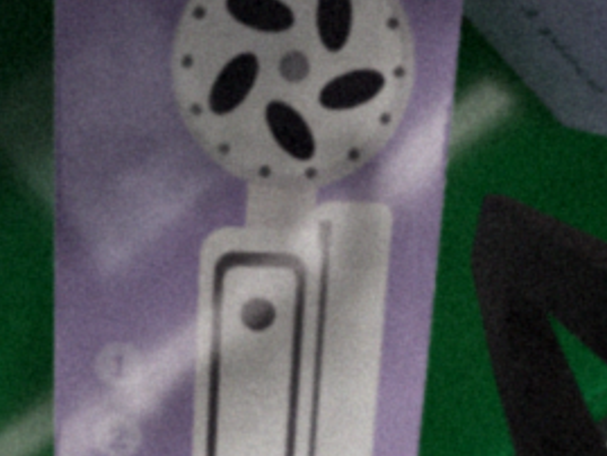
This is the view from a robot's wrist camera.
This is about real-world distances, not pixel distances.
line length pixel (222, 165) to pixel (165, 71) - 2.2 cm.
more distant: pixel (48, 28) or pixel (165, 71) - Pixel (48, 28).
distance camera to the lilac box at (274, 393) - 14.6 cm.
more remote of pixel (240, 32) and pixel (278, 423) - Pixel (278, 423).
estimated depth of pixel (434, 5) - 12.9 cm.
